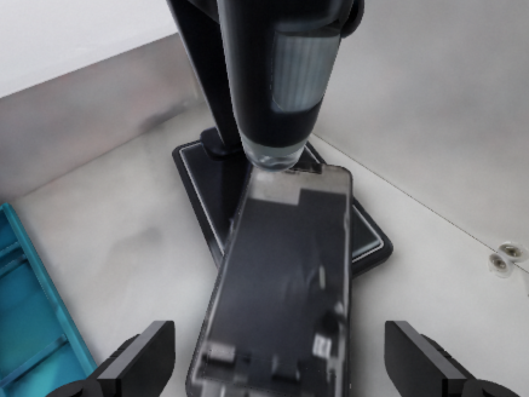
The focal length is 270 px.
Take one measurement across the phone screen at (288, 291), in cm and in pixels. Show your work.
Physical span ≈ 6.9 cm
Endpoints: (217, 275), (350, 305)
Span in pixels = √((350 - 217)² + (305 - 275)²) = 136 px
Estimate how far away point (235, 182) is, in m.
0.178
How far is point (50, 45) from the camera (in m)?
0.178
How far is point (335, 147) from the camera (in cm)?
21.0
